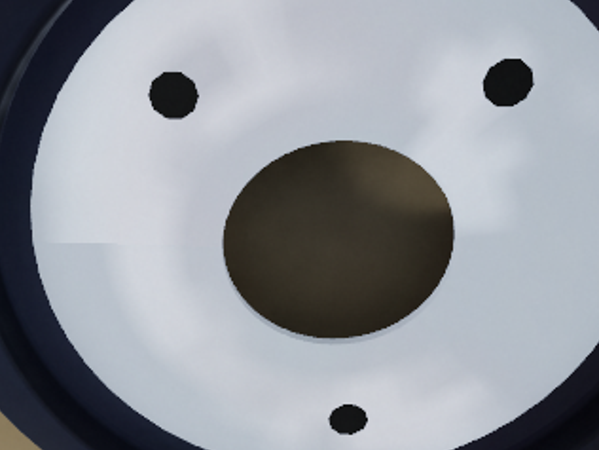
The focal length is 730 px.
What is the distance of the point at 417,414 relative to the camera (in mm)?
81

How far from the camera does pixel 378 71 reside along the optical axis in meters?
0.06

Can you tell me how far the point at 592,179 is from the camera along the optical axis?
0.07 metres

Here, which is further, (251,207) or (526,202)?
(251,207)

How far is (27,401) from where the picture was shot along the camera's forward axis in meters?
0.07

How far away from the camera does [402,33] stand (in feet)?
0.20

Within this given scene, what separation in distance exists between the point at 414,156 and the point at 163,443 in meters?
0.04

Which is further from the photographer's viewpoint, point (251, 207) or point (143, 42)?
point (251, 207)

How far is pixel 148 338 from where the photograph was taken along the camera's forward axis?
75 mm

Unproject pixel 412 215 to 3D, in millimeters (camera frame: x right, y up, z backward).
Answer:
(15, 1, -98)

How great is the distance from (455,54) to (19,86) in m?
0.04

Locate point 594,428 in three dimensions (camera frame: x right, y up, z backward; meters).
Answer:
(0.030, -0.021, -0.077)

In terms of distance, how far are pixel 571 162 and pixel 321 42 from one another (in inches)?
1.00

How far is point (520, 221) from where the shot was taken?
0.07 m

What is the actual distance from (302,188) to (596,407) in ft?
0.14

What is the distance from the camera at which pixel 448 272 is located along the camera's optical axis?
0.238 ft

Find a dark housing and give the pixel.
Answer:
(152,97)
